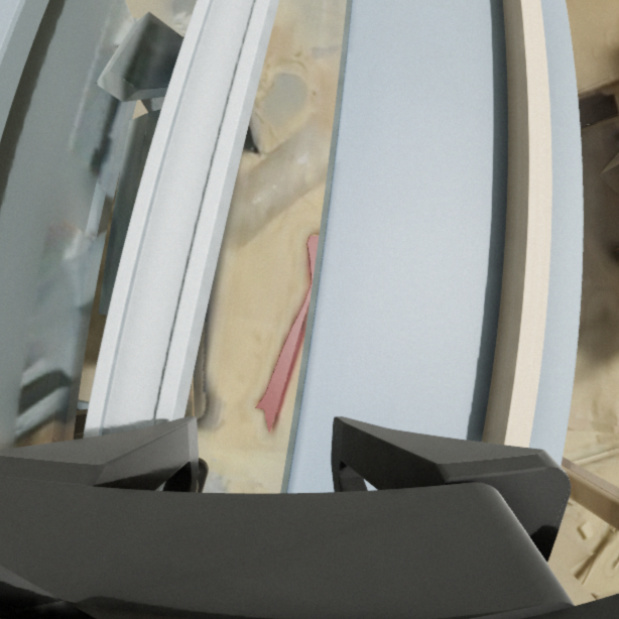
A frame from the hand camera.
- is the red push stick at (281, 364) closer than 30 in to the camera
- No
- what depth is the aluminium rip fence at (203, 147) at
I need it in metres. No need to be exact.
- Measured from the camera, the aluminium rip fence at (203, 147) is 0.18 m away.
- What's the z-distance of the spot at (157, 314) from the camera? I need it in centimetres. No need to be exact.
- The estimated depth of the spot at (157, 314) from the camera is 17 cm.
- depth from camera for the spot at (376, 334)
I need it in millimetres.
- The spot at (376, 334) is at a depth of 226 mm.
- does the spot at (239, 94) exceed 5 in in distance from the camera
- Yes
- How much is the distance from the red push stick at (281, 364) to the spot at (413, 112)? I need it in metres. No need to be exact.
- The segment joining the red push stick at (281, 364) and the spot at (413, 112) has a length of 0.88 m.
